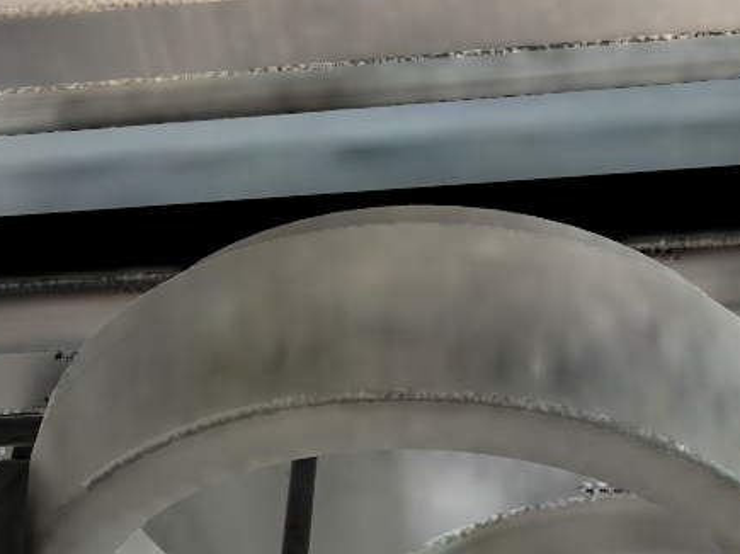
1. Please tell me the depth of pixel (138, 172) as seen from the camera.
A. 13.2cm
B. 46.9cm
C. 88.4cm
D. 24.9cm
D
2. Please tell me the depth of the ring at (257, 344) as seen from the camera.
A. 12.8cm
B. 9.0cm
B
3. Please tell me the depth of pixel (395, 430) as seen from the camera.
A. 4.3cm
B. 8.7cm
B
4. Please tell me the depth of pixel (633, 233) as seen from the camera.
A. 9.9cm
B. 4.6cm
C. 21.1cm
D. 2.2cm
C
5. Please tell me the depth of pixel (344, 514) as seen from the camera.
A. 49.5cm
B. 26.2cm
B
6. Please tell me the depth of pixel (472, 51) as seen from the camera.
A. 2.7cm
B. 9.5cm
C. 5.1cm
D. 17.8cm
D
7. Find the distance between pixel (507, 162) and the camera.
A. 40.6cm
B. 23.7cm
B
8. depth of pixel (679, 238)
A. 52.2cm
B. 33.0cm
C. 20.9cm
C
